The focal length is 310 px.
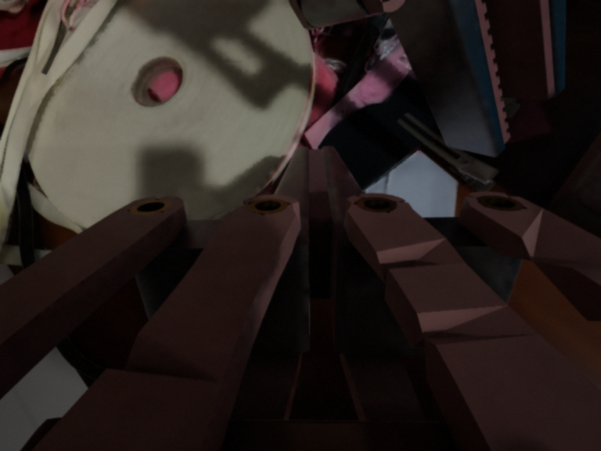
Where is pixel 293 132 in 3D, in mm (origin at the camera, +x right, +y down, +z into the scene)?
(-3, -45, 151)

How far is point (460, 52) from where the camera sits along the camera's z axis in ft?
0.260

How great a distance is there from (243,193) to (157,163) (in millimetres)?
51

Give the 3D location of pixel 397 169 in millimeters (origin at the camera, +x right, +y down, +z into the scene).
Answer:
(46, -27, 149)

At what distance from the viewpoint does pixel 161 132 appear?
16.5 centimetres

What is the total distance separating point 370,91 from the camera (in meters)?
0.157

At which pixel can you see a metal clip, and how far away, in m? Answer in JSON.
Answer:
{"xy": [468, 171], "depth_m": 0.138}

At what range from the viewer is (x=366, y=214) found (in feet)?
0.147

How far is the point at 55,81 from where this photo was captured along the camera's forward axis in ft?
0.588

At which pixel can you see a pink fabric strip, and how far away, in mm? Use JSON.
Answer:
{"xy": [368, 92], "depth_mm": 157}

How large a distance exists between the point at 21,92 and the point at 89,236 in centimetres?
20.5

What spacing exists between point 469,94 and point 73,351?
0.639 feet

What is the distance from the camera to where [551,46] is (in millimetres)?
93

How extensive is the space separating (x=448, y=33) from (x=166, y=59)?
0.157 metres

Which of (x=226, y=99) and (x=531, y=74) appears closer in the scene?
(x=531, y=74)

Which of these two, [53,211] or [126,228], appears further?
[53,211]

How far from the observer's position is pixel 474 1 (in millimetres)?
74

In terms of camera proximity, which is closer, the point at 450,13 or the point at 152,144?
the point at 450,13

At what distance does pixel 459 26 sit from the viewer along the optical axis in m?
0.075
